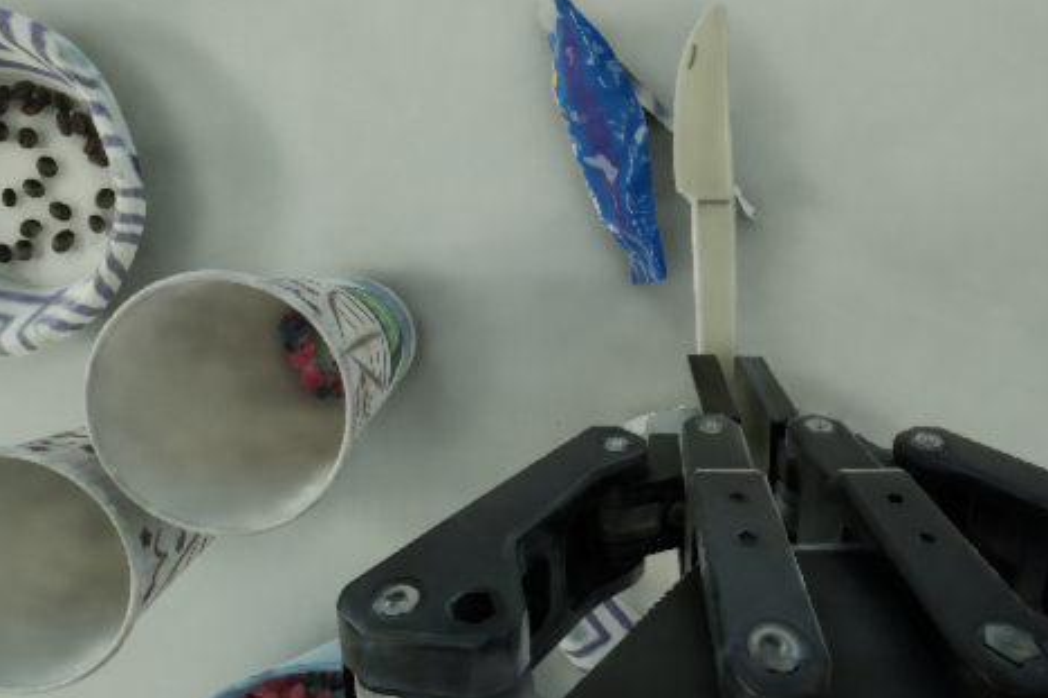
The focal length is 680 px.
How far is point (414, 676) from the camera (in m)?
0.079
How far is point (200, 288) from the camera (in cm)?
23.4
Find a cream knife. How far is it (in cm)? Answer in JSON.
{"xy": [701, 120], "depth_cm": 19.3}
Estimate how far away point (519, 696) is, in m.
0.080
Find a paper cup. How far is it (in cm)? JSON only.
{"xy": [241, 445], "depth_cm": 27.0}
